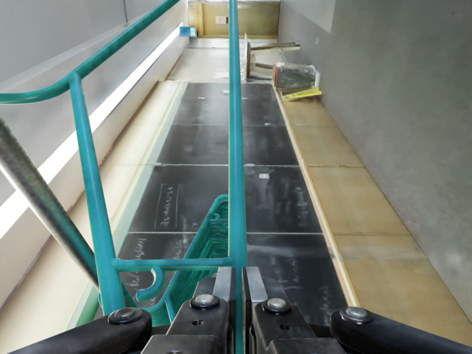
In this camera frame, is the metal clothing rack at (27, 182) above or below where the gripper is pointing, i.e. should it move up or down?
up

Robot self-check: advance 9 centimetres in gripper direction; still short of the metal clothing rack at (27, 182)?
yes

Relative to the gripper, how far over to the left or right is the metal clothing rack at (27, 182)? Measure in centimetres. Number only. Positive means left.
19.7

